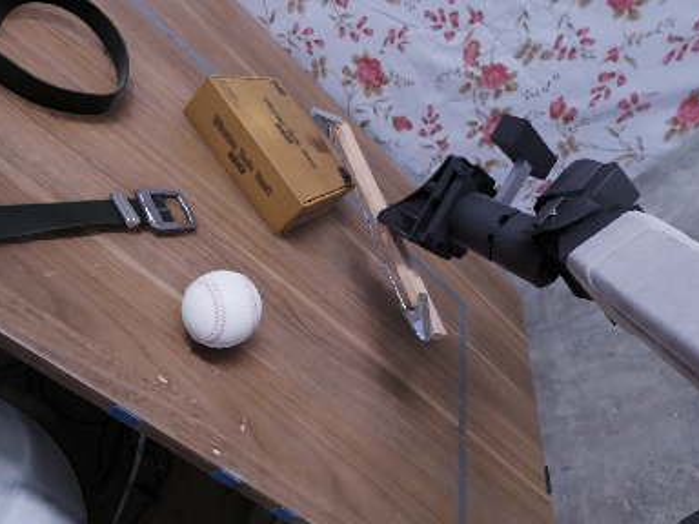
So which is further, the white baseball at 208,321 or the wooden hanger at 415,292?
wooden hanger

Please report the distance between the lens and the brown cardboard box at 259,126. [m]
0.506

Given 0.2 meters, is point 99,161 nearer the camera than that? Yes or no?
no

